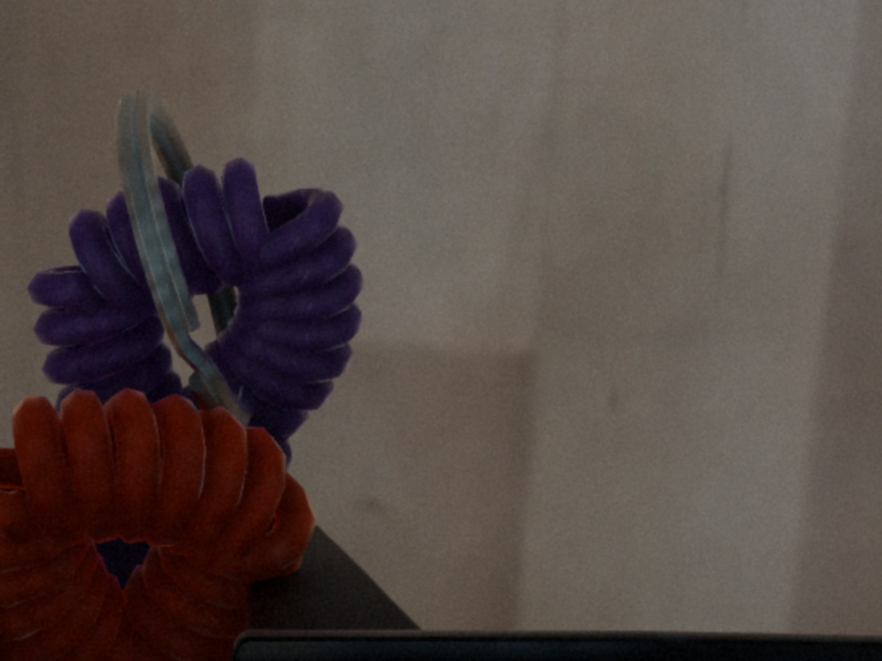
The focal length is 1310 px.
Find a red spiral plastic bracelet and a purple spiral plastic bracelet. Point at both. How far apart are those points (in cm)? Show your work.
Red spiral plastic bracelet: at (197, 584), depth ≈ 8.5 cm
Purple spiral plastic bracelet: at (278, 358), depth ≈ 9.7 cm
Offset in the image plane ≈ 1.4 cm
Depth offset = 9.7 − 8.5 = 1.2 cm
Total distance = √(offset in the image plane² + depth offset²) = √(1.4² + 1.2²) = 1.8 cm
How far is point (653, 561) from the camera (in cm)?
22.1
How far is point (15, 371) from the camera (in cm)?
21.2
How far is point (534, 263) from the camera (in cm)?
21.0
